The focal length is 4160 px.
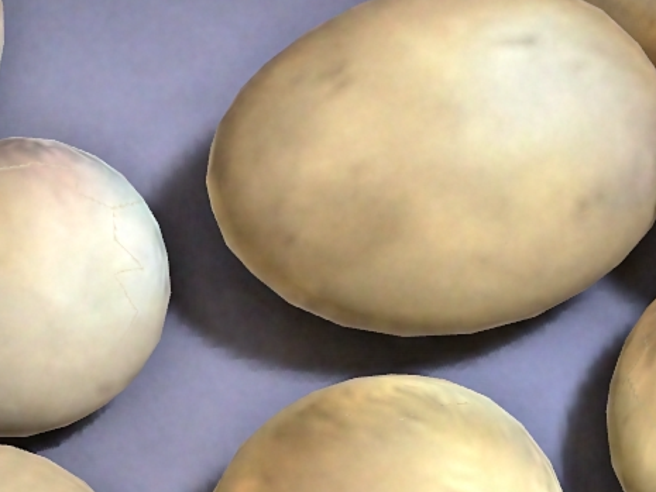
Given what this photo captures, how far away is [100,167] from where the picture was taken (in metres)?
0.456

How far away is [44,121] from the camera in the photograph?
18.86 inches

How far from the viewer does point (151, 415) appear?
462 millimetres

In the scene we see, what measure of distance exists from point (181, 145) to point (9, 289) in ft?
0.129

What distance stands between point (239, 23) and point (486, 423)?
0.072 meters

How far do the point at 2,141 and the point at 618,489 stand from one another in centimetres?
7.8

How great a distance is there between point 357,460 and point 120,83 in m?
0.072

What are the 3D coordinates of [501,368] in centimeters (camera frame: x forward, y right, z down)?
(46.2, 1.9, 1.4)

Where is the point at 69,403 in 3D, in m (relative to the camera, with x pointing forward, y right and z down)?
(0.448, -0.028, 0.017)

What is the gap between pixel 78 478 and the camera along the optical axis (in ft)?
1.454

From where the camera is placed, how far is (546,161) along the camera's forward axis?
1.440ft

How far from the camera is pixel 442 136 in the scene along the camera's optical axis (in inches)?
17.20

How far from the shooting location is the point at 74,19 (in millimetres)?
485

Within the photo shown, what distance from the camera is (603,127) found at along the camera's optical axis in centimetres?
44.2

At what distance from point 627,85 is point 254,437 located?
56 millimetres

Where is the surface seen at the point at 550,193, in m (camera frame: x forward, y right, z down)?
(0.440, 0.024, -0.006)

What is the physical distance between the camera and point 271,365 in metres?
0.464

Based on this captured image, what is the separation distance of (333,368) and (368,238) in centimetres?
2.8
